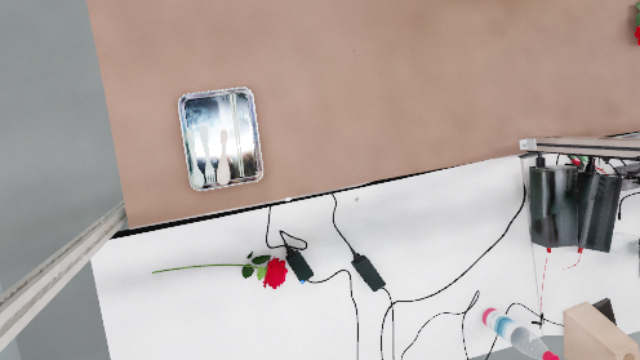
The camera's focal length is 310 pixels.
[request] Estimate the distance from the camera to the surface at x=196, y=306.
(A) 1.875 m
(B) 4.125 m
(C) 0.852 m
[reply] (C) 0.852 m
[request] Estimate the distance from the camera to the silver metal tray at pixel x=218, y=114.
(A) 0.552 m
(B) 0.778 m
(C) 1.095 m
(D) 1.542 m
[reply] (B) 0.778 m
[request] Estimate the distance from the camera to the surface at x=60, y=124.
(A) 1.214 m
(B) 0.701 m
[reply] (A) 1.214 m
